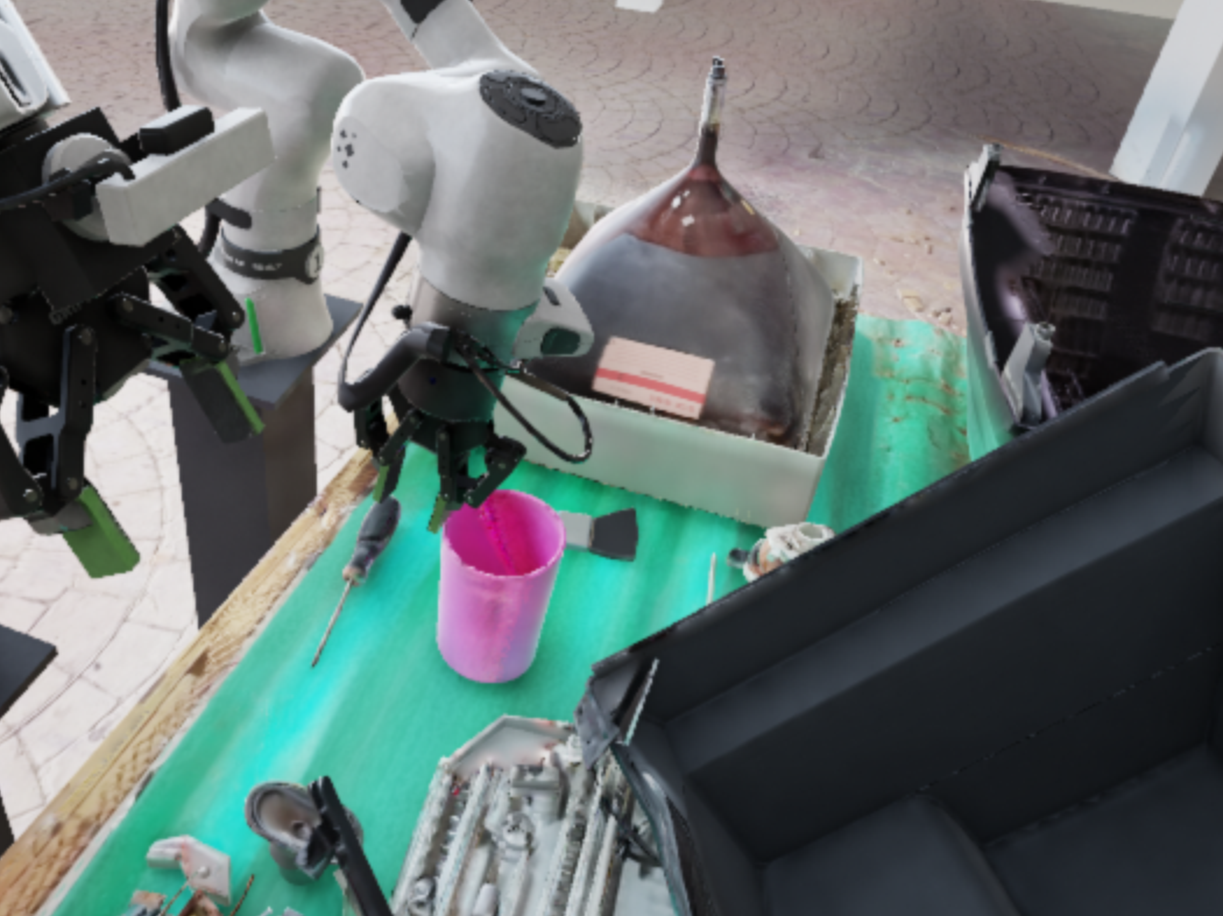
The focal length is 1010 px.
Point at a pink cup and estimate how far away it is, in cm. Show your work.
Location: (483, 576)
Edge pixels: (465, 677), (516, 492)
Size in the image = sqrt((516 - 465)^2 + (677 - 492)^2) = 192 px
Real size ≈ 16.4 cm
Distance from the camera = focal length * real size / size in the image = 1010 * 16.4 / 192 = 86.3 cm
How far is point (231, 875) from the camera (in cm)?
71.4
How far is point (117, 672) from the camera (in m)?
1.778
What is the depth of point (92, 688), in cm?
174.7
